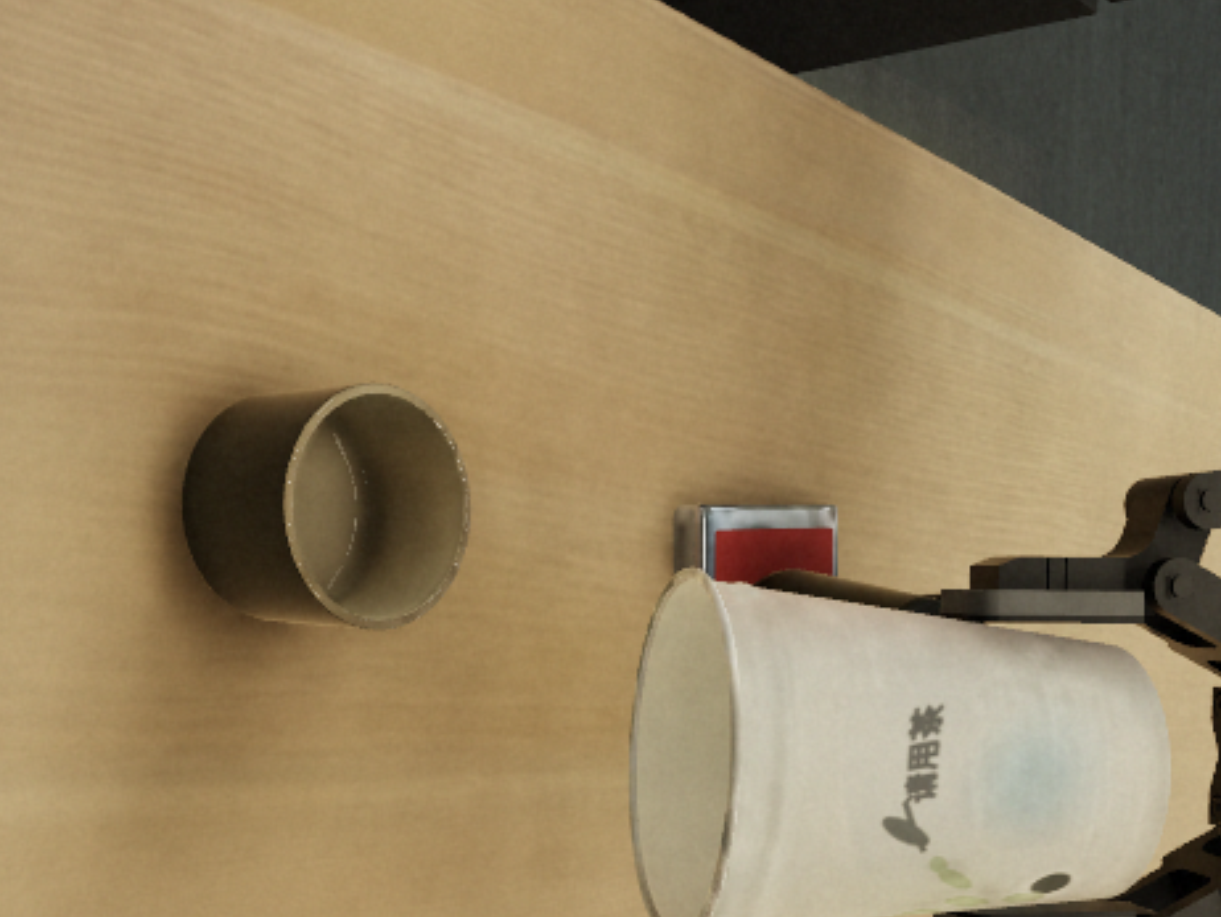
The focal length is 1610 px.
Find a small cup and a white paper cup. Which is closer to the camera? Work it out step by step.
Small cup: at (350, 545), depth ≈ 40.5 cm
White paper cup: at (984, 807), depth ≈ 30.2 cm
Comparison: 30.2 < 40.5
Closer: white paper cup
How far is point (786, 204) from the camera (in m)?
0.562
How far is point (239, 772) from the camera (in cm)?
38.8
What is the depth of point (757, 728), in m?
0.285
